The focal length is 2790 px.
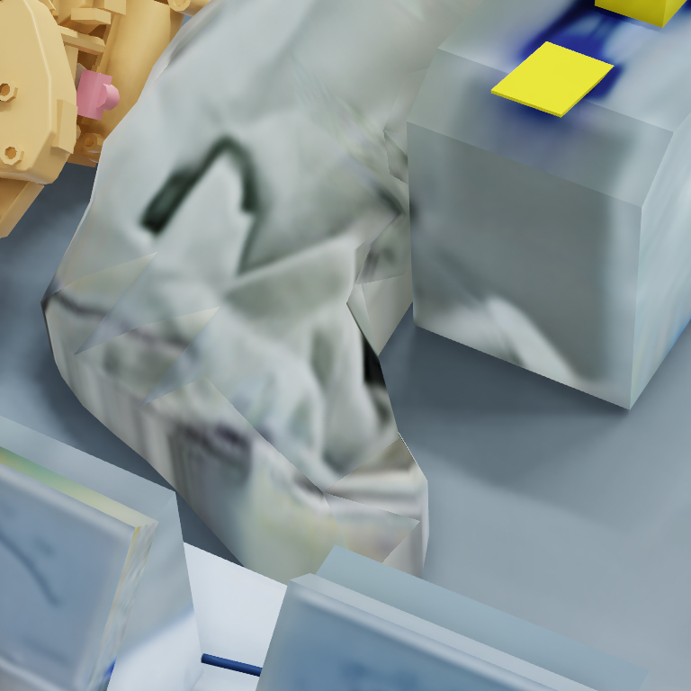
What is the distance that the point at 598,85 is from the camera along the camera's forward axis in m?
0.656

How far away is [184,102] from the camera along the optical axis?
2.283 ft

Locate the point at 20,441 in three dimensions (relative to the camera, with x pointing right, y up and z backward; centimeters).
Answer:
(-6.3, -1.8, -53.8)

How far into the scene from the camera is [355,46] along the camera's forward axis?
28.66 inches

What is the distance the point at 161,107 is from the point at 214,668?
0.572ft

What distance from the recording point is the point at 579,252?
2.190 feet

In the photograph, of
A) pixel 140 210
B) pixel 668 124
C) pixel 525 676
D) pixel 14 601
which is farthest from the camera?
pixel 140 210

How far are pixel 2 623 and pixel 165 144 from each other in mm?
198

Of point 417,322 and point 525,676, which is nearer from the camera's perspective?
point 525,676

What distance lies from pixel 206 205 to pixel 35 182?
4.9 cm

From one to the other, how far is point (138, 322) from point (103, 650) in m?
0.173

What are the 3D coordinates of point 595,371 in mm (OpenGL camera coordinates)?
(62, -6, -698)

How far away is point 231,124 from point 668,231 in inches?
4.37

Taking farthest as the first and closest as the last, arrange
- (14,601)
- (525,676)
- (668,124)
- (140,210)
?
1. (140,210)
2. (668,124)
3. (14,601)
4. (525,676)

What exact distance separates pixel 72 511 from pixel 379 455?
5.72 inches

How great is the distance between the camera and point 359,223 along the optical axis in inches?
27.14

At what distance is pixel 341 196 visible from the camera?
0.693 metres

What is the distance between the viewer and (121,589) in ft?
1.699

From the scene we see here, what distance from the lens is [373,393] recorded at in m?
0.660

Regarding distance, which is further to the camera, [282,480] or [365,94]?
[365,94]

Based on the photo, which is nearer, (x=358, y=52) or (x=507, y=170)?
(x=507, y=170)

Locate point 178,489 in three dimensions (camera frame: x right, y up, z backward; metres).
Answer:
(-0.041, -0.036, -0.692)

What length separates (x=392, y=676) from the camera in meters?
0.499
